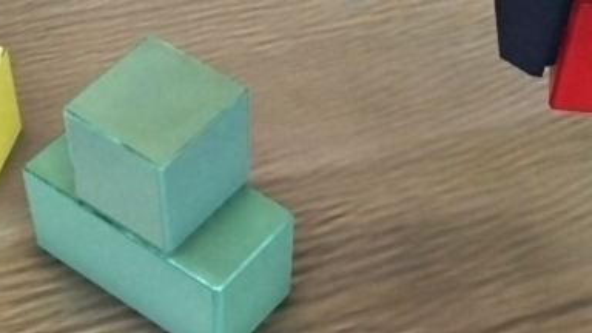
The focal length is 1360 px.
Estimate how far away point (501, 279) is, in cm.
33.2
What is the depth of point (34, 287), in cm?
33.6
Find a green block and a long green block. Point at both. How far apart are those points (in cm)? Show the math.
Green block: pixel (167, 176), depth: about 28.2 cm
Long green block: pixel (233, 264), depth: about 30.1 cm
Offset across the image: about 2.3 cm
Depth offset = 30.1 - 28.2 = 1.9 cm
Total distance = sqrt(offset across the image^2 + depth offset^2) = sqrt(2.3^2 + 1.9^2) = 3.0 cm
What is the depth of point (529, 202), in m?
0.347
